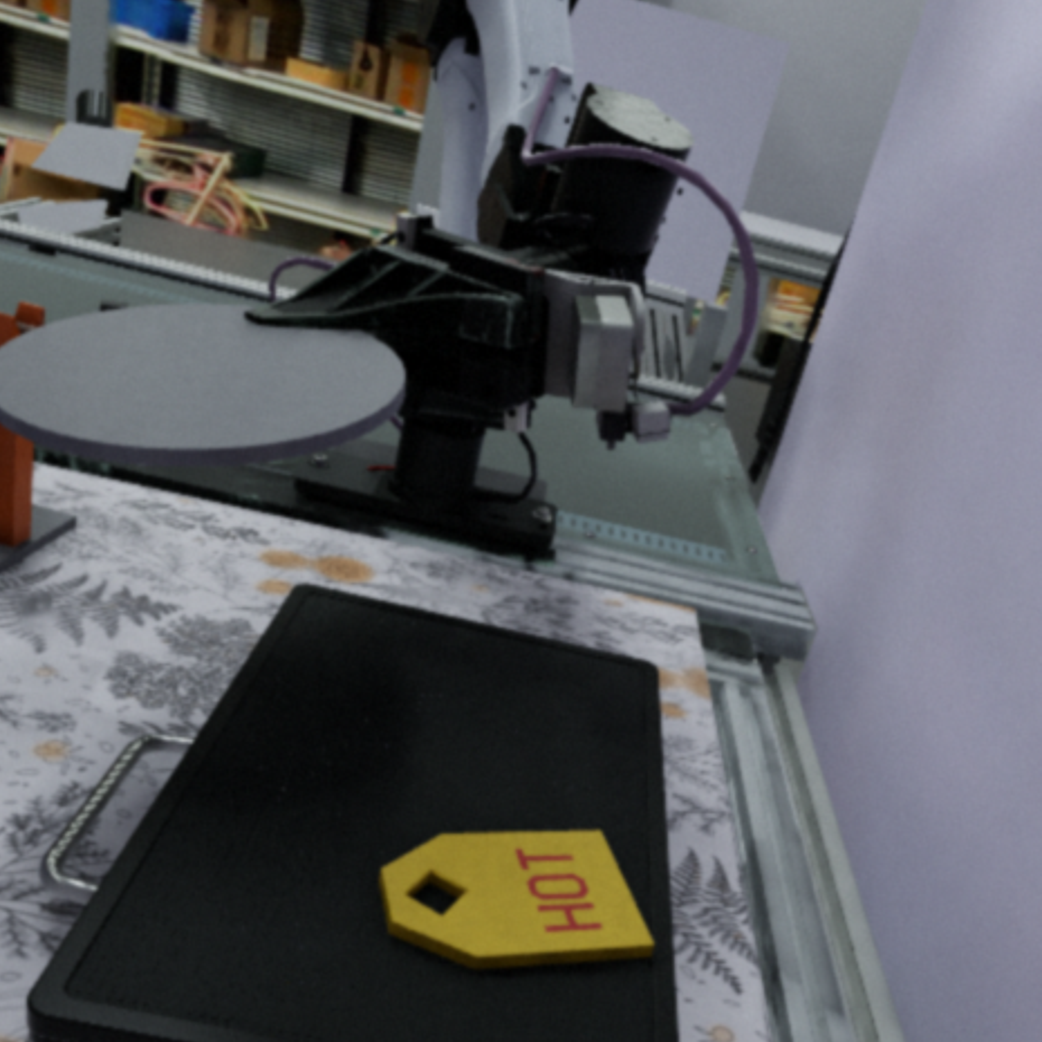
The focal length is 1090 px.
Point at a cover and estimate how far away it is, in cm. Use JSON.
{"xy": [207, 359], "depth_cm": 44.8}
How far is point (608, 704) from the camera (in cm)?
54.4
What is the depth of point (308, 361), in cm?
45.8
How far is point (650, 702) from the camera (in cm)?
55.4
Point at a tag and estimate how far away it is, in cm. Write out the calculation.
Location: (503, 919)
Opposite edges: (383, 904), (631, 895)
Size in pixels = √((631 - 383)² + (904 - 895)²) = 248 px
True size ≈ 9.3 cm
Depth = focal length × true size / size in pixels = 1090 × 9.3 / 248 = 40.9 cm
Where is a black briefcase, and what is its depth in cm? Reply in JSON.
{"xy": [270, 910], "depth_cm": 37.0}
